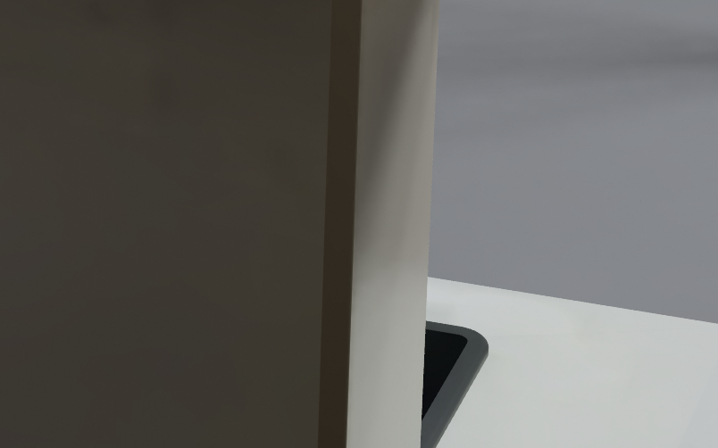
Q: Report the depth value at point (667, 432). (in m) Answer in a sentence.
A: The distance from the camera to point (667, 432) is 1.57 m.
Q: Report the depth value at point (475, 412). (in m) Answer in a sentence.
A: The distance from the camera to point (475, 412) is 1.57 m.
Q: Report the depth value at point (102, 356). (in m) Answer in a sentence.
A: The distance from the camera to point (102, 356) is 1.40 m.
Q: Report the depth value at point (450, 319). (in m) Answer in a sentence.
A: The distance from the camera to point (450, 319) is 1.64 m.
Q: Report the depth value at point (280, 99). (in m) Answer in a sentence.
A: The distance from the camera to point (280, 99) is 1.34 m.
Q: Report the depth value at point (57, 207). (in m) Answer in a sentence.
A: The distance from the camera to point (57, 207) is 1.38 m.
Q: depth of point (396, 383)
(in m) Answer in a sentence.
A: The camera sees point (396, 383) at a depth of 1.42 m.
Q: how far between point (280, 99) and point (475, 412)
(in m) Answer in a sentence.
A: The distance separating point (280, 99) and point (475, 412) is roughly 0.27 m.
